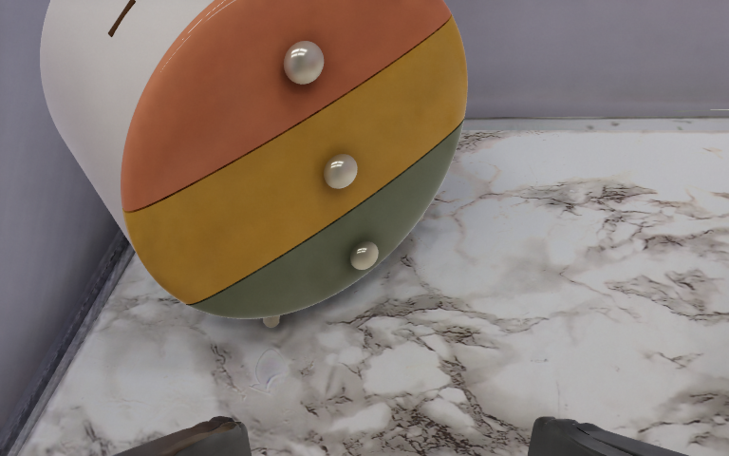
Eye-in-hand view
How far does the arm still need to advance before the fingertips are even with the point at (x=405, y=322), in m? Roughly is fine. About 0.27 metres along the axis.
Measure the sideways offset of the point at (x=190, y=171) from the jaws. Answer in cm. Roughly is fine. 9 centimetres left to line up with the point at (x=190, y=171).
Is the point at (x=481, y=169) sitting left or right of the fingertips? From what I can see, right.
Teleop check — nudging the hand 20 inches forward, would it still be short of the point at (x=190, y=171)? Nope.
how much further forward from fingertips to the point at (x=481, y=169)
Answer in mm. Around 406 millimetres forward.
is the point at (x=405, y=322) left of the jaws Nope.
